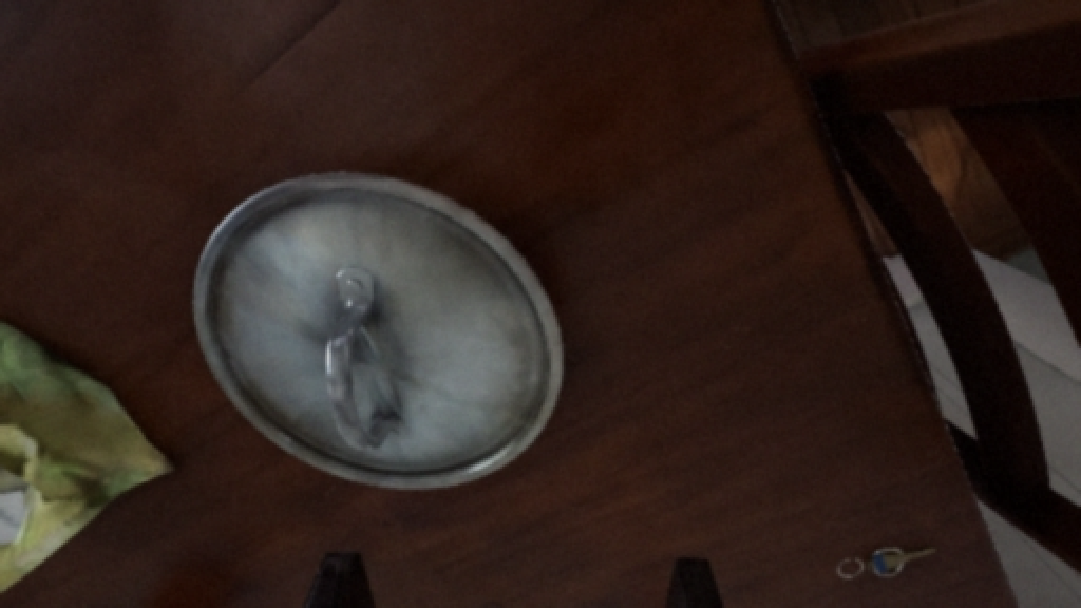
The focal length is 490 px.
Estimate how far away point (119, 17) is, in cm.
22.7
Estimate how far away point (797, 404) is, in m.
0.301
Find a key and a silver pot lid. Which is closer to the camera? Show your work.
Key: pixel (885, 564), depth ≈ 35.3 cm
Silver pot lid: pixel (400, 362), depth ≈ 25.2 cm
Compare the depths: 25.2 < 35.3
Closer: silver pot lid
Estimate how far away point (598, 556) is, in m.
0.372
